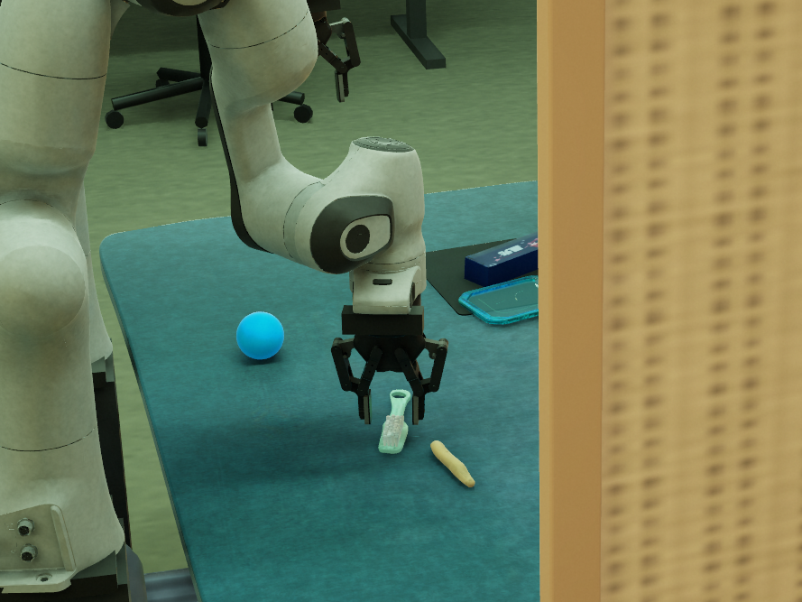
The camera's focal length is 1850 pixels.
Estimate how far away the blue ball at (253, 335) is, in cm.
239.0
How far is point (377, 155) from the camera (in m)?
2.021
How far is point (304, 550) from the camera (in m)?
1.960
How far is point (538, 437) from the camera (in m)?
2.192
